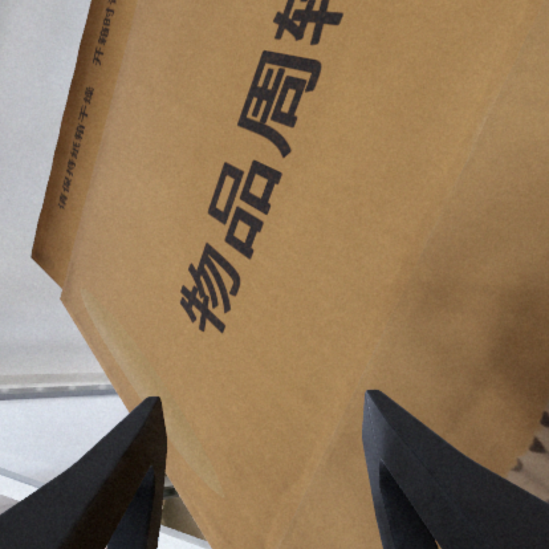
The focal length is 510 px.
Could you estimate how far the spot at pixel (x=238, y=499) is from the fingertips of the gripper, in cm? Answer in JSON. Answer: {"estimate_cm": 11.9}
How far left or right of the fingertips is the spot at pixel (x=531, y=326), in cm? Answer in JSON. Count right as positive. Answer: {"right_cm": 7.0}
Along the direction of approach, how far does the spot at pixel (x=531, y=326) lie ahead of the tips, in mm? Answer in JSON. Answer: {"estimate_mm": 27}
